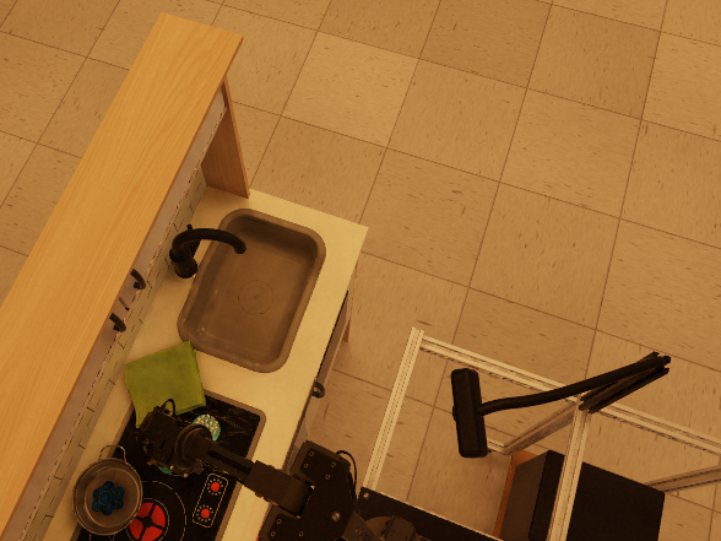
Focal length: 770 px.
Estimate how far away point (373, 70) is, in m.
2.183
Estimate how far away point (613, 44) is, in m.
2.169
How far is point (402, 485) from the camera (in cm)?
170.7
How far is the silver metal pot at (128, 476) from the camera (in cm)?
108.2
